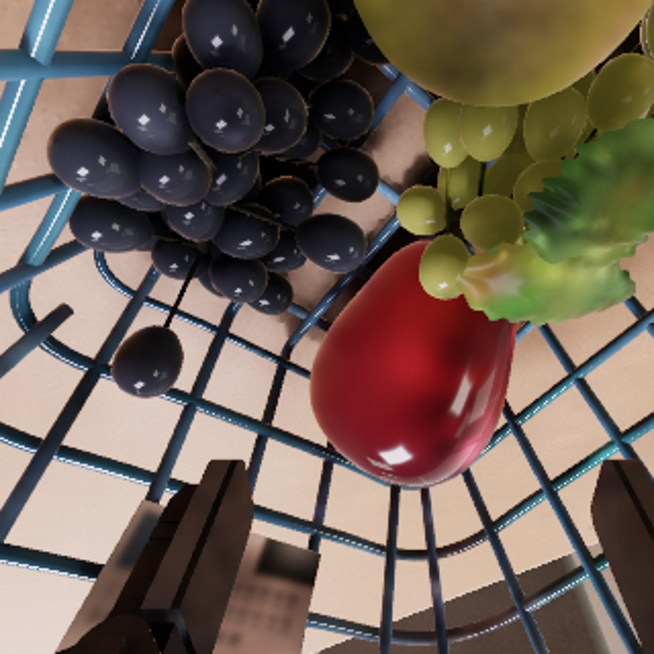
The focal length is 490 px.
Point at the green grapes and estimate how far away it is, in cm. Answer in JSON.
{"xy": [565, 260], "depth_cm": 12.7}
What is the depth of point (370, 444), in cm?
15.1
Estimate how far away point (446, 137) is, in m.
0.141
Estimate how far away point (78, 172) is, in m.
0.099
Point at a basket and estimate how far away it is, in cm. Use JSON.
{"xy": [260, 624], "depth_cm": 14.1}
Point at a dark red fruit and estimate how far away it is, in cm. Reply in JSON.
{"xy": [417, 405], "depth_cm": 14.8}
